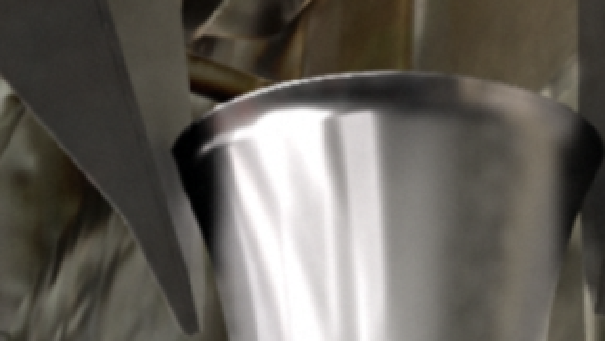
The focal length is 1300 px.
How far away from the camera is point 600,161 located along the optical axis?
0.190m

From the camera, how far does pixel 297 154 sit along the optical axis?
17.0cm

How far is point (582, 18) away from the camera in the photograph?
20.3cm

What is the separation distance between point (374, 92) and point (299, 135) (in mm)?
11

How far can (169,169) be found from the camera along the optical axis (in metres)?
0.186

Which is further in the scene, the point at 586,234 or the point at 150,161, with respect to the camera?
the point at 586,234

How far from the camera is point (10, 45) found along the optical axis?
6.36 inches

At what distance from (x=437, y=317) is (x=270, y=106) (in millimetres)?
35

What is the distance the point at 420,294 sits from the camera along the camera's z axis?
0.541ft

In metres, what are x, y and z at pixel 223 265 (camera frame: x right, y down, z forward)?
(-0.011, 0.013, 0.181)

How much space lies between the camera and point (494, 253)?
0.169 m

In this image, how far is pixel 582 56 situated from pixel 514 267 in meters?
0.047

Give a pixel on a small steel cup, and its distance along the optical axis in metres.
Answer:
[458, 209], 0.168 metres

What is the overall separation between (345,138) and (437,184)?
13 millimetres

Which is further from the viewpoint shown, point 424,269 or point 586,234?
point 586,234

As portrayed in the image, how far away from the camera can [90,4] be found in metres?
0.158

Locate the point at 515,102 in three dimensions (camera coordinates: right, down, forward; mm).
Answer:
(28, -9, 171)
